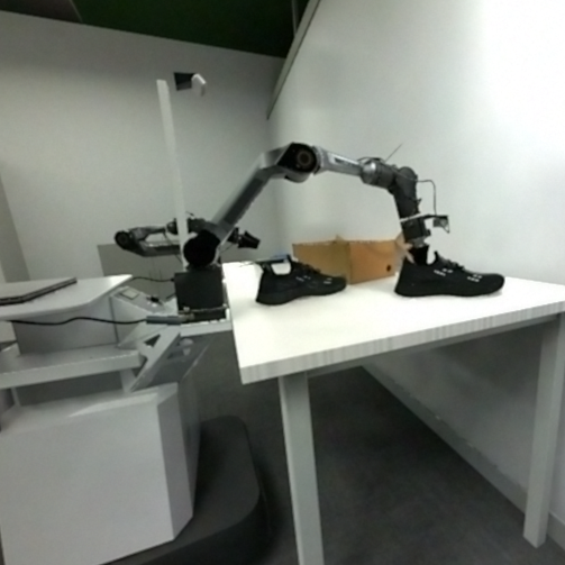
Operator: What's the 3D distance the spot at (550, 330) to the black shoe located at (306, 276)? Round it.
Robot: About 62 cm.
Operator: Between the spot at (370, 374) and the spot at (403, 556), what's the distance? Round it.
Robot: About 111 cm.
Operator: How far does the camera sit from the black shoe located at (306, 276)? Round it.
Robot: About 79 cm.
Operator: Is the spot at (497, 137) at a shallower depth than the spot at (370, 374)? Reply YES or NO.
Robot: YES.
Operator: between the spot at (382, 208) and the spot at (439, 499) which is further from camera
Robot: The spot at (382, 208).
Operator: How far is the spot at (403, 556) from me, looking through this camera? Round it.
Robot: About 78 cm.
